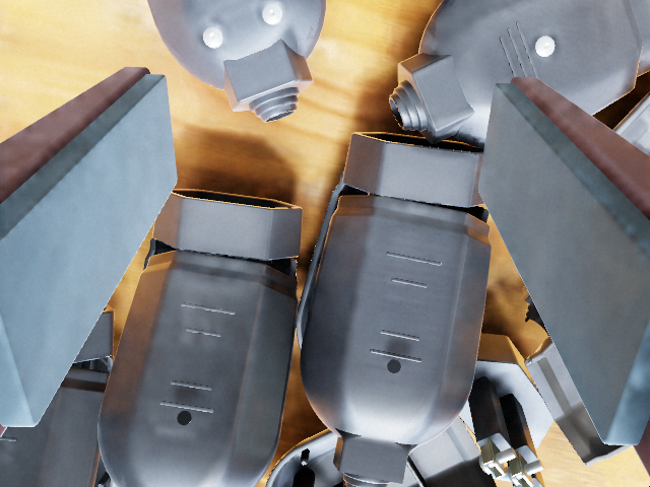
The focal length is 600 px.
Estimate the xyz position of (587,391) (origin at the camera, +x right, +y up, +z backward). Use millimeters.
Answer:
(27, -15, -61)

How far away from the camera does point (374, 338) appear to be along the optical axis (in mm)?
145

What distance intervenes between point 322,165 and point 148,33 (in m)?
0.061

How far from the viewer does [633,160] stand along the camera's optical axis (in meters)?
0.066

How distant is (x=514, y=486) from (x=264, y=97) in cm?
11.9

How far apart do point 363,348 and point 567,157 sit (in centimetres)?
8.6

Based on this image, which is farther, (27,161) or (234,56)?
(234,56)

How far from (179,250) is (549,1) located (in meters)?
0.109

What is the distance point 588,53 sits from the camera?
0.143m

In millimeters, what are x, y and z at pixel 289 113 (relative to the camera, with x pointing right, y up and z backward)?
(-9, 34, -158)

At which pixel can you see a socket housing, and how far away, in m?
(391, 369), 0.144 m

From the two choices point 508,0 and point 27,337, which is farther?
point 508,0

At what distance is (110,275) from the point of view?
76mm

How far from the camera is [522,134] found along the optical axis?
0.083m

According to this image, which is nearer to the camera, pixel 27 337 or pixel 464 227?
pixel 27 337

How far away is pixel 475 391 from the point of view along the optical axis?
16.4 centimetres

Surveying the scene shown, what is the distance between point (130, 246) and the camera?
0.273ft

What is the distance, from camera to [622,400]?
0.054 meters
